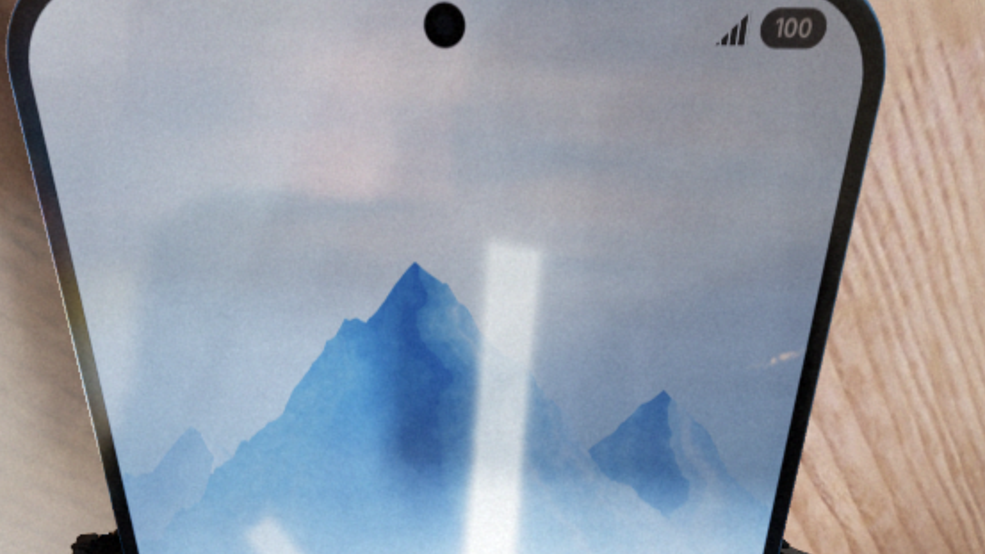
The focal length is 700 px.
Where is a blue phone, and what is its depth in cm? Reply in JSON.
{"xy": [278, 234], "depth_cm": 6.5}
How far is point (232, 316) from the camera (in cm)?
6.8
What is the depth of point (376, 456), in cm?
7.5
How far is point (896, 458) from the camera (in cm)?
23.4
